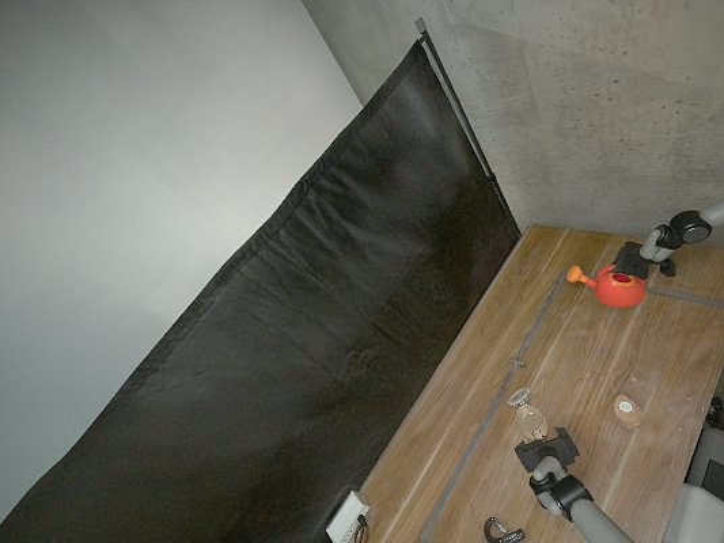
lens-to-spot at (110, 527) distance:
69 centimeters
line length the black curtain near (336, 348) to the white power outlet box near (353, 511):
56 centimeters
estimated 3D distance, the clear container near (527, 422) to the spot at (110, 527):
105 centimeters
